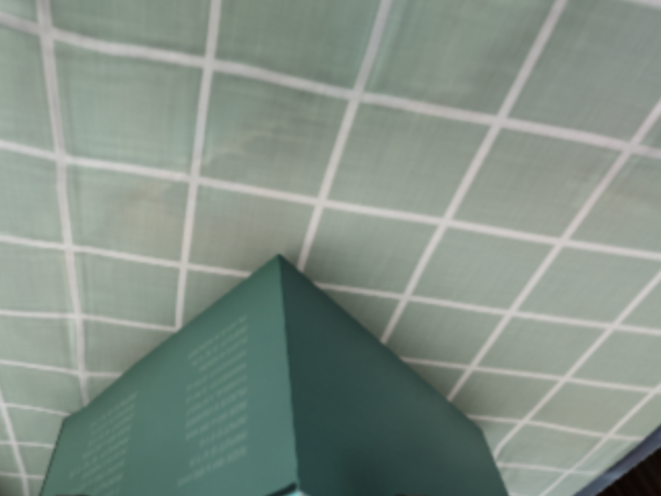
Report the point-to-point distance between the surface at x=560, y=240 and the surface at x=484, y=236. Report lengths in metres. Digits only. 0.030
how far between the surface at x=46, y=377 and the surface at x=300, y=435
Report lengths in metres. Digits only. 0.157
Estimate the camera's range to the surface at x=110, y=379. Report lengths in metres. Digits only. 0.212
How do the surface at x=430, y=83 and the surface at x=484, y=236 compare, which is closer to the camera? surface at x=430, y=83
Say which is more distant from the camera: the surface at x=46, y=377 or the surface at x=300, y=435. surface at x=46, y=377
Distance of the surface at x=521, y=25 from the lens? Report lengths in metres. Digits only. 0.145
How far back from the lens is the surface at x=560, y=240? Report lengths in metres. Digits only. 0.194
